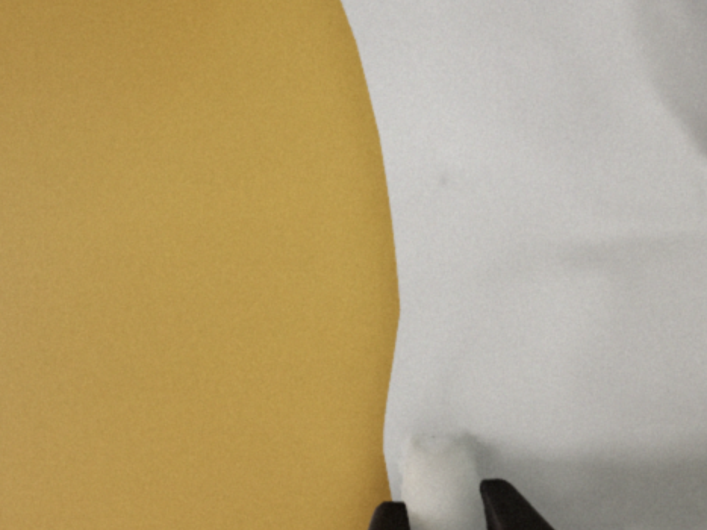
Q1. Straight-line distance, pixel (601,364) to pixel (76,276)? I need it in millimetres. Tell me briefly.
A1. About 66 millimetres apart.

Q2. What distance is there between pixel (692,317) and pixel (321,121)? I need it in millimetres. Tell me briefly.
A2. Estimated: 51 millimetres.

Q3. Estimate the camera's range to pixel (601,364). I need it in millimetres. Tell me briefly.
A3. Close to 95 millimetres.

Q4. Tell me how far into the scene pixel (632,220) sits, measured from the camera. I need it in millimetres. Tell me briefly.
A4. Maybe 95 millimetres.

